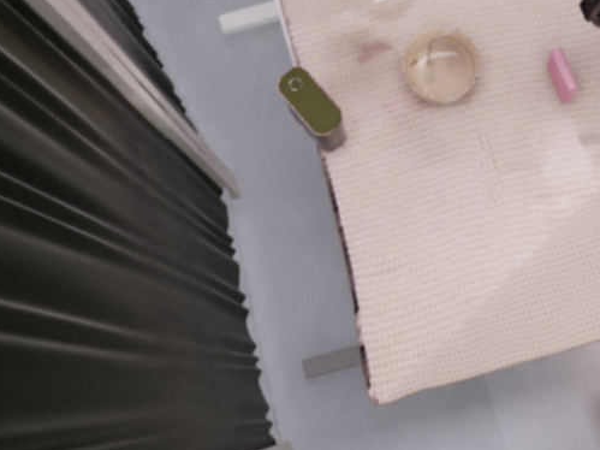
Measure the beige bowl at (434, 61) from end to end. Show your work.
True size ≈ 12.1 cm
Opposite edges: (413, 91), (467, 37)
Size in the image = √((467 − 413)² + (91 − 37)²) = 76 px
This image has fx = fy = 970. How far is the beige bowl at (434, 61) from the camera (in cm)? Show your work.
Distance = focal length × true size / size in the image = 970 × 12.1 / 76 = 154.4 cm
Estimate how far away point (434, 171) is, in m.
1.527
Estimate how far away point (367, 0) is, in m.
1.601
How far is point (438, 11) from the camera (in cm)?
158.8
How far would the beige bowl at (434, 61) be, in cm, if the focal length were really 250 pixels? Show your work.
Distance = focal length × true size / size in the image = 250 × 12.1 / 76 = 39.8 cm
